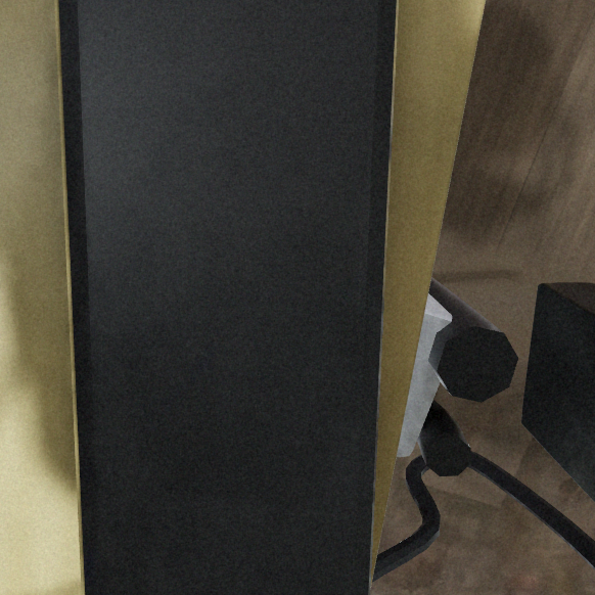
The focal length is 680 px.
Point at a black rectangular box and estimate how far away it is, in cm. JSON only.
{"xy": [194, 201], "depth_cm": 13.1}
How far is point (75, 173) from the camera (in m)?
0.13
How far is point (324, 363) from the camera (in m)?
0.14
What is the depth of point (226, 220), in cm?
13.2
